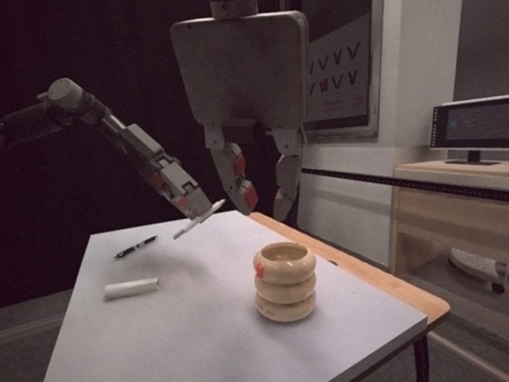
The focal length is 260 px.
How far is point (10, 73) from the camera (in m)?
1.34
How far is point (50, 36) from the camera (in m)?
1.40
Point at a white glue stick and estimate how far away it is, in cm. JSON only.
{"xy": [128, 288], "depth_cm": 48.4}
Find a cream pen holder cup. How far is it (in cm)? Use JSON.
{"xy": [290, 289], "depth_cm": 38.6}
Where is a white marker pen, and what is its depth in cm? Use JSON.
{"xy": [193, 223], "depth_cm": 52.9}
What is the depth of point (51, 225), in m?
1.55
